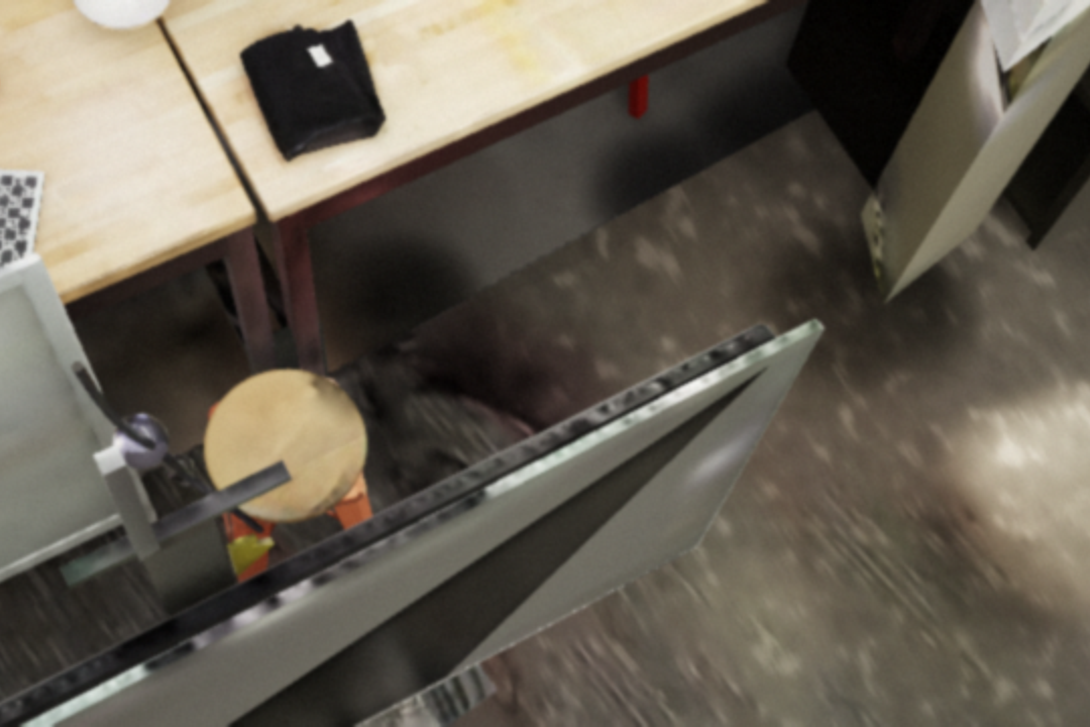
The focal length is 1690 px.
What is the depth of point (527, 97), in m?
2.911
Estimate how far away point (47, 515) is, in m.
3.053
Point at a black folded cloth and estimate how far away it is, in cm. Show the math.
Position in the image: (313, 69)
Opposite edges: (258, 106), (368, 69)
Apparent size = √((368 - 258)² + (106 - 69)²) = 116 px
Real size ≈ 19.9 cm
Distance = focal length · real size / apparent size = 1690 · 19.9 / 116 = 289.9 cm
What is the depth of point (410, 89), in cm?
290.5
